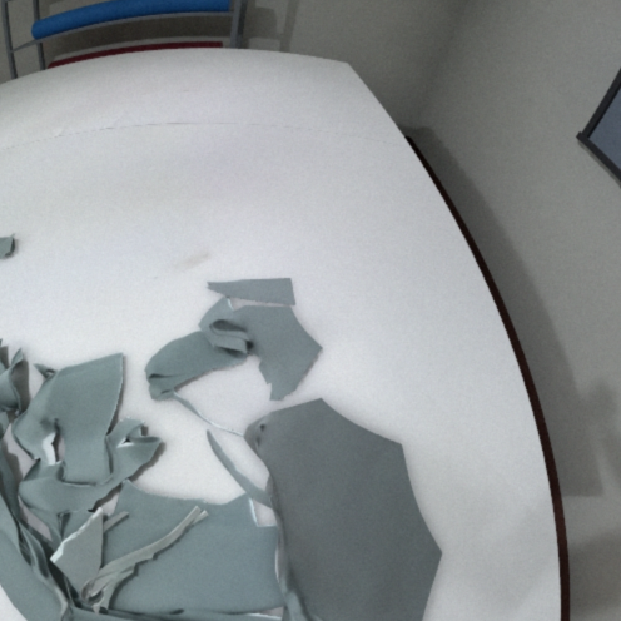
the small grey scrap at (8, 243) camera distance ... 12.7 inches
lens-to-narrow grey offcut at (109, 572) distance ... 6.4 inches
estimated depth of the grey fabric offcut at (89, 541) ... 6.9 inches
